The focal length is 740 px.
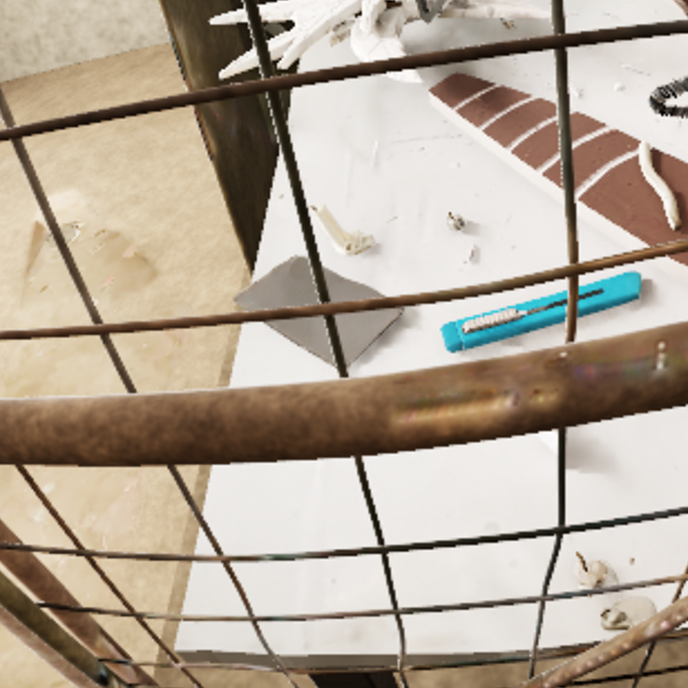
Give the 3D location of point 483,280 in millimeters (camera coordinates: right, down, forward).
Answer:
(102, -45, 532)

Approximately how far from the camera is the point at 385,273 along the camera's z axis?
56.0 centimetres

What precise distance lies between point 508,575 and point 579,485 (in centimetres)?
6.6

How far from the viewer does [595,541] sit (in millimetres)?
372

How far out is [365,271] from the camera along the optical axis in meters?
0.567

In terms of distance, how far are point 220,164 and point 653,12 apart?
741 mm

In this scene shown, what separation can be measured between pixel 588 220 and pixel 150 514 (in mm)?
1054

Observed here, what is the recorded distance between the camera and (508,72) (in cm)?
75.0

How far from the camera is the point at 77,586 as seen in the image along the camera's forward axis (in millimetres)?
1250

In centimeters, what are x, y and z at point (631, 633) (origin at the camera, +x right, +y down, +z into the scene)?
(12.5, 13.2, 29.6)

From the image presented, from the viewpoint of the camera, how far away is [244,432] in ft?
0.618

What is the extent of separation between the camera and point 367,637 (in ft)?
1.190

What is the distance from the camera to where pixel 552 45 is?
0.426 feet

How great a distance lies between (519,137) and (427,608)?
1.489ft
